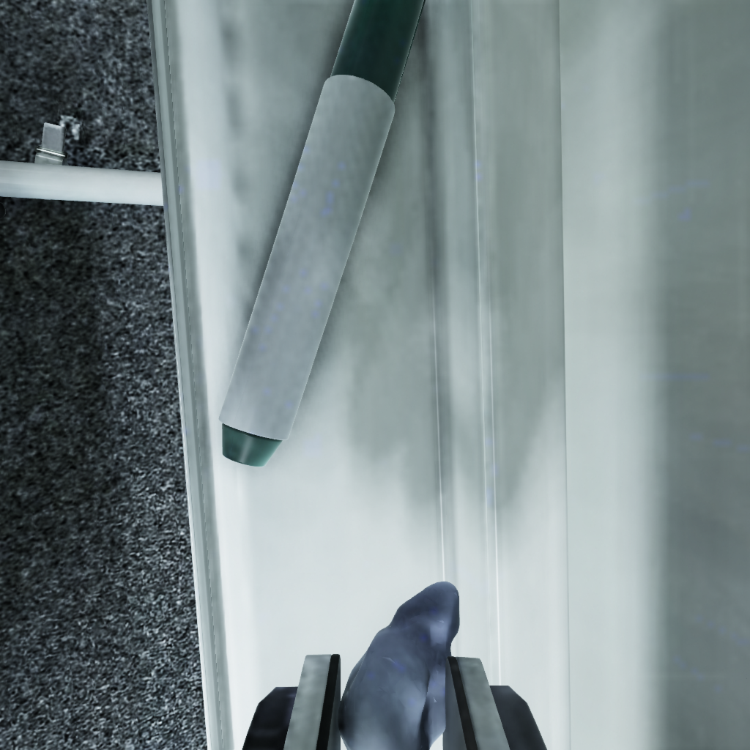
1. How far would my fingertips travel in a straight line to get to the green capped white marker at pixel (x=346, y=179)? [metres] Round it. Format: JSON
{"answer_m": 0.11}
